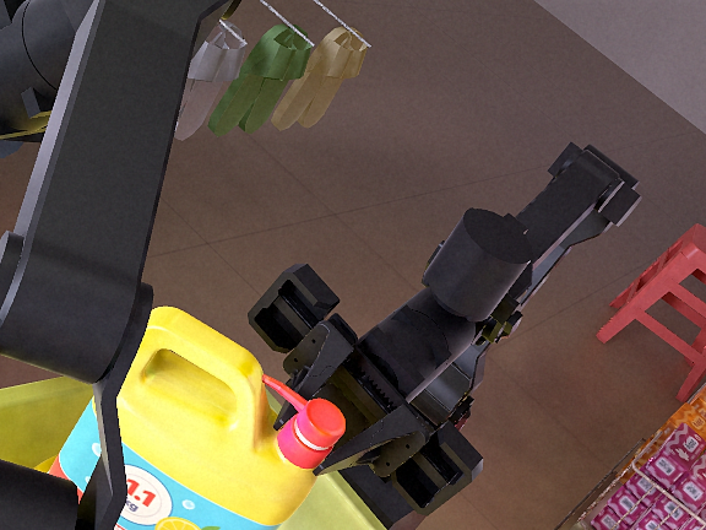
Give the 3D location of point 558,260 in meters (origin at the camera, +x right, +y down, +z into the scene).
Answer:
(0.199, -0.004, 1.071)

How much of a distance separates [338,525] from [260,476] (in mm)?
370

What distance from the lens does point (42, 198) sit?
1.142 ft

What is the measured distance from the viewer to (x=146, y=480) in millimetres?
692

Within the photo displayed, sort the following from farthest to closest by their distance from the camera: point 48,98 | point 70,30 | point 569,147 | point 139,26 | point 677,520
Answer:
point 677,520 → point 569,147 → point 48,98 → point 70,30 → point 139,26

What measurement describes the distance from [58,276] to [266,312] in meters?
0.450

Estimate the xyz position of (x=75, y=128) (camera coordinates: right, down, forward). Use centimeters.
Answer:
(-9.3, -4.6, 36.7)

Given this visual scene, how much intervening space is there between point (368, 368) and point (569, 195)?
0.970ft

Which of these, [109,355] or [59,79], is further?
[59,79]

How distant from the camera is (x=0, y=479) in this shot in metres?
0.351

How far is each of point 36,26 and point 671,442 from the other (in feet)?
4.123

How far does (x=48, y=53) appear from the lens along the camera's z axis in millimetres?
503

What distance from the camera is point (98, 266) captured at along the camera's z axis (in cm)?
34.5

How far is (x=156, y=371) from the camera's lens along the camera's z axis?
0.688m

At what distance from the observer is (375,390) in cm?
76.9

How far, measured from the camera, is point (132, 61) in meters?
0.395

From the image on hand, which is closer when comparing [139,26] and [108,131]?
[108,131]
